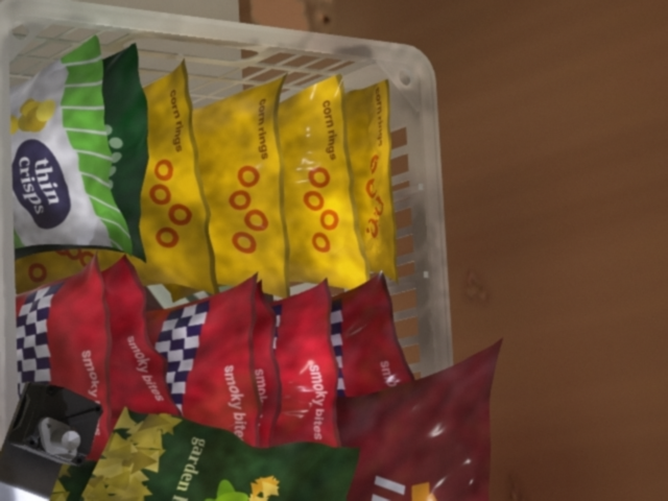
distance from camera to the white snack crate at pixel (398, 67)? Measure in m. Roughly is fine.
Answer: 1.4 m.
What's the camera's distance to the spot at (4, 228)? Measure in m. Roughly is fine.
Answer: 1.2 m.
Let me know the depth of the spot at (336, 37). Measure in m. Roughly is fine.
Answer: 1.3 m.
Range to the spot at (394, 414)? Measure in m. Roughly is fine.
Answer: 1.3 m.
